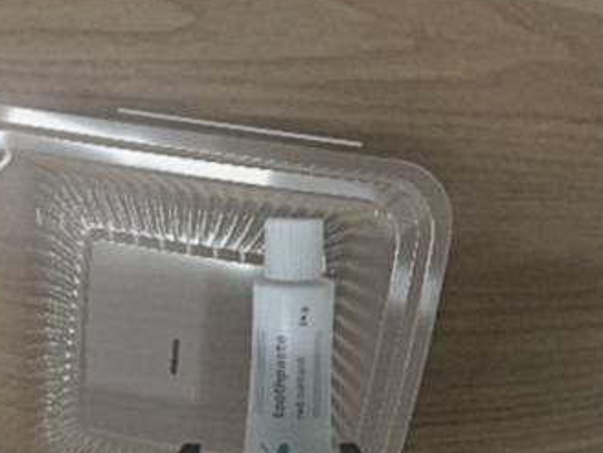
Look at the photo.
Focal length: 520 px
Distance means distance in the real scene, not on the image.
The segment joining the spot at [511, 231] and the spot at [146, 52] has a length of 5 in.
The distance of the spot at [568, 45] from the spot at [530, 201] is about 2 in.
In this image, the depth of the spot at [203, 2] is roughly 6 in.
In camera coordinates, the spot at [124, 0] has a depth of 6 in.
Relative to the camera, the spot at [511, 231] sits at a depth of 7 in.
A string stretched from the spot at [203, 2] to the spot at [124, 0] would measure 1 in.
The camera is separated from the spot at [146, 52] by 6 in.
